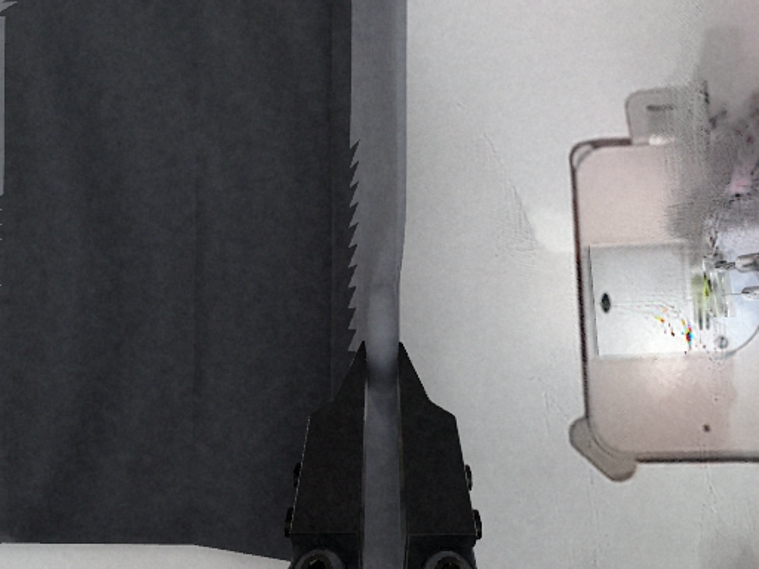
What is the remaining forward travel for the fingers to reach the white sewing machine at column 715, row 273?
A) 13.9 cm B) 8.9 cm
B) 8.9 cm
Give the lateral move that would center the gripper on the sewing machine slide plate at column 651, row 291.
A) right by 15.3 cm B) left by 15.3 cm
A) right by 15.3 cm
Is the white sewing machine at column 715, row 273 located at the right of the gripper, in this picture?
A) Yes B) No
A) Yes
What is the remaining forward travel for the fingers to reach the sewing machine slide plate?
A) 4.4 cm B) 17.2 cm C) 2.2 cm D) 8.7 cm
D) 8.7 cm
